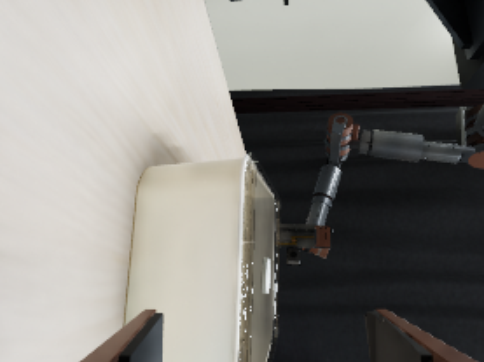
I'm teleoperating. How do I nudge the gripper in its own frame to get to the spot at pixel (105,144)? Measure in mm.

90 millimeters left; 88 millimeters up; 69 millimeters forward.

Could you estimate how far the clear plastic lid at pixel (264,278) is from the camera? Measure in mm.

Approximately 327 millimeters.

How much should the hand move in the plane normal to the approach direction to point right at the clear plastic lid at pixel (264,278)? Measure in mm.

15 millimeters right; 19 millimeters down.

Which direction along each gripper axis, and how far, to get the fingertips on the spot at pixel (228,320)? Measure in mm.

17 millimeters left; 18 millimeters down; 88 millimeters forward.

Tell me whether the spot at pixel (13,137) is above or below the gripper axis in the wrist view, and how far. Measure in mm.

78 millimeters up.

